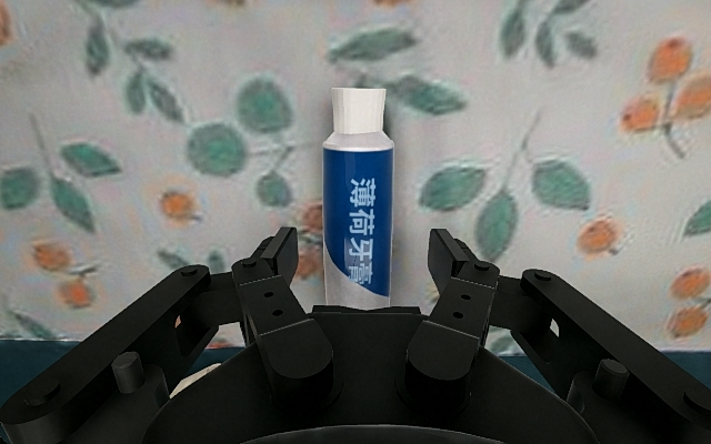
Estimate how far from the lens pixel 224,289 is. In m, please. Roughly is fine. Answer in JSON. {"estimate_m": 0.10}
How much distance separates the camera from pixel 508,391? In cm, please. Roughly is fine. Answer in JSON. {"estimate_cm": 6}
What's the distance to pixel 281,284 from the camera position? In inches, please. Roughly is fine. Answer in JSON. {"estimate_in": 3}
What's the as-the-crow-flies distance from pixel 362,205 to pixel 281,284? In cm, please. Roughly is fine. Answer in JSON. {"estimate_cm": 7}
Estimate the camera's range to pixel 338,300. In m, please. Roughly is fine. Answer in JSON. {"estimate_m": 0.18}
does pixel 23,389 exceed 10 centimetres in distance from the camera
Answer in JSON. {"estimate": false}
